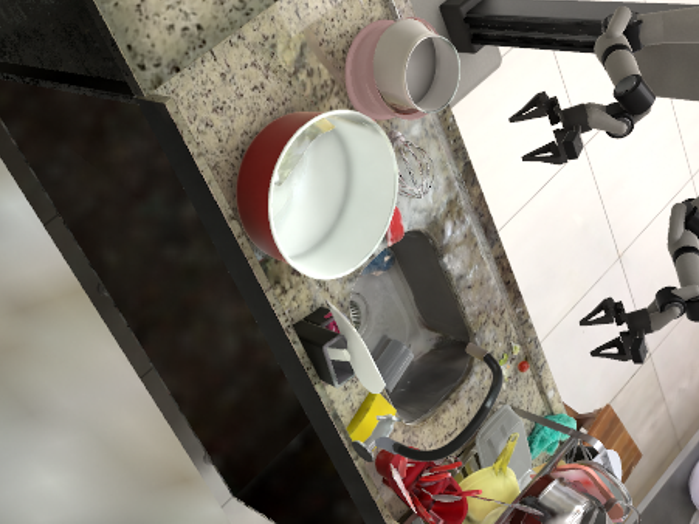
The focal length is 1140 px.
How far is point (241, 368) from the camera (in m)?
3.098
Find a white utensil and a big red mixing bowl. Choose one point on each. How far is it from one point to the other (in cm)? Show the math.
White utensil: pixel (363, 358), depth ≈ 213.2 cm
Big red mixing bowl: pixel (285, 220), depth ≈ 217.5 cm
Difference across the image ≈ 29.8 cm
Depth difference = 217.5 − 213.2 = 4.3 cm
Distance = √(difference across the image² + depth difference²) = √(29.8² + 4.3²) = 30.1 cm
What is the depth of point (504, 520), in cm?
240.9
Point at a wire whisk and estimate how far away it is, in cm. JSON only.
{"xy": [394, 137], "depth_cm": 228.4}
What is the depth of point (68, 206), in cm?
267.7
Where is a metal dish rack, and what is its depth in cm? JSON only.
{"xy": [569, 442], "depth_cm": 251.3}
